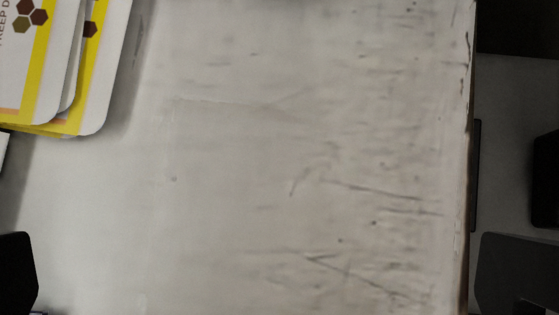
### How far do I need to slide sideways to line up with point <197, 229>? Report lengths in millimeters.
40 mm to the left.

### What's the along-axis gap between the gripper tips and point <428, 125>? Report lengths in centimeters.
16.5 cm.

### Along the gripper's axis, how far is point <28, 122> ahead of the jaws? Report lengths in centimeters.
15.4 cm.

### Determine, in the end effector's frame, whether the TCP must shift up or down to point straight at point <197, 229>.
Down.

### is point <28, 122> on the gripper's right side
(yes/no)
No.

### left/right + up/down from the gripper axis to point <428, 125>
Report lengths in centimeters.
8.7 cm to the right, then 1.2 cm down.

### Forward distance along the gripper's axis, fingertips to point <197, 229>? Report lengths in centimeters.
14.5 cm.

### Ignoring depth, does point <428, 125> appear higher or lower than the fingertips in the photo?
Higher.

